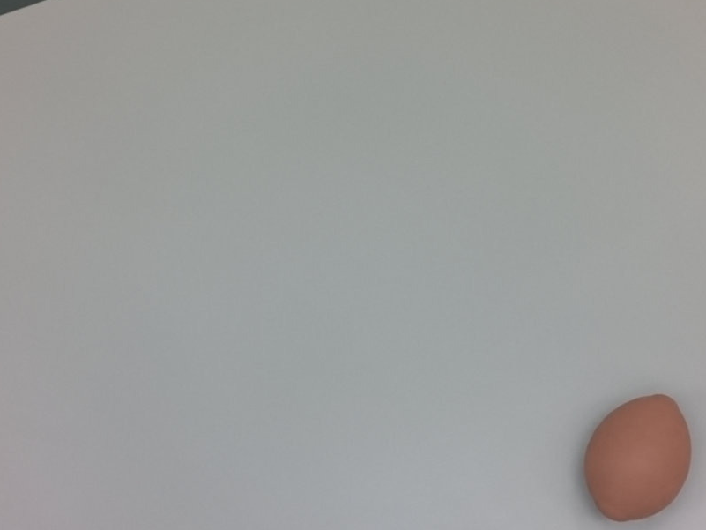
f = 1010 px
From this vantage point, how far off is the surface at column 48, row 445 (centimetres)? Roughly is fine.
About 64 cm from the camera.
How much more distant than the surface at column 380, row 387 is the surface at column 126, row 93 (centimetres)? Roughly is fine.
10 cm behind.
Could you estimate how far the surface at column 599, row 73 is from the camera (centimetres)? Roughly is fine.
I'd estimate 63 cm.
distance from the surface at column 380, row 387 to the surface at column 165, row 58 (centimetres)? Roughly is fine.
The distance is about 28 cm.
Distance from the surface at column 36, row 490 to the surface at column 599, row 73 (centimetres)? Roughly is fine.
I get 44 cm.
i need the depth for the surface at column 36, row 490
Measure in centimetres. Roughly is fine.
Close to 63 cm.
